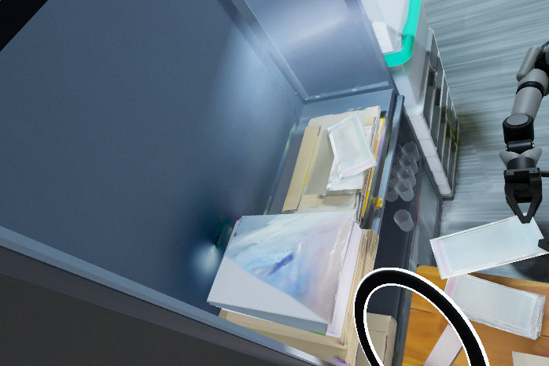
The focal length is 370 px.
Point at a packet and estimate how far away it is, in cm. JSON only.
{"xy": [502, 244], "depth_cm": 73.9}
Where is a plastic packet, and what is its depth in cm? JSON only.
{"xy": [487, 304], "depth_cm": 89.7}
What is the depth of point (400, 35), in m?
1.03
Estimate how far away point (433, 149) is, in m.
1.33
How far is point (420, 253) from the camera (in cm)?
126.8
